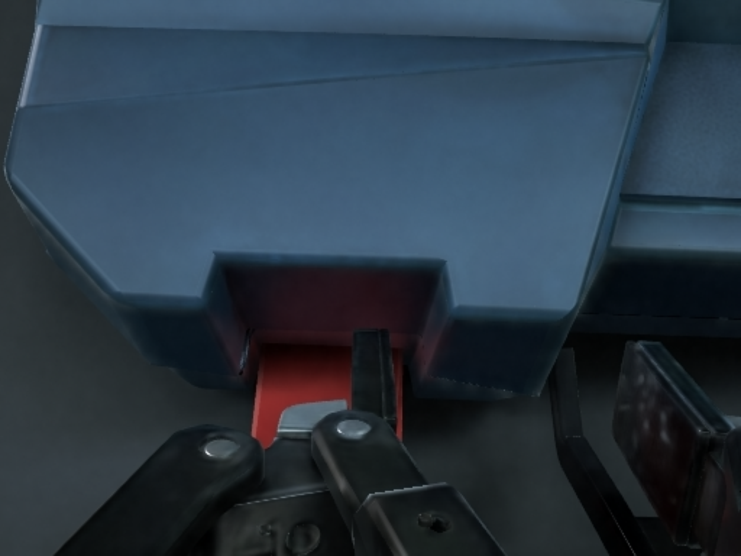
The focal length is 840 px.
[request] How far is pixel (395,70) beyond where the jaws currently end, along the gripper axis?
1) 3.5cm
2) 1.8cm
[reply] 2) 1.8cm
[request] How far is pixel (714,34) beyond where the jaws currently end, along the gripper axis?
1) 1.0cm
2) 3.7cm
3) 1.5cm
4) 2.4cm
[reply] 2) 3.7cm
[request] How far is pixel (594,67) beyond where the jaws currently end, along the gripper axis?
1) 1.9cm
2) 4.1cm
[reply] 1) 1.9cm
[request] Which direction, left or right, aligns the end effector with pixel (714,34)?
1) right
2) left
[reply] 1) right
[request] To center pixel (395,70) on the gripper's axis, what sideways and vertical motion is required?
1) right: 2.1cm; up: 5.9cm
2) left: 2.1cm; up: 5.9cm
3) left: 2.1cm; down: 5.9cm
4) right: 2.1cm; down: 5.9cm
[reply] 2) left: 2.1cm; up: 5.9cm
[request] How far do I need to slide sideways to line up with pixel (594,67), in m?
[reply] Right: 0.019m
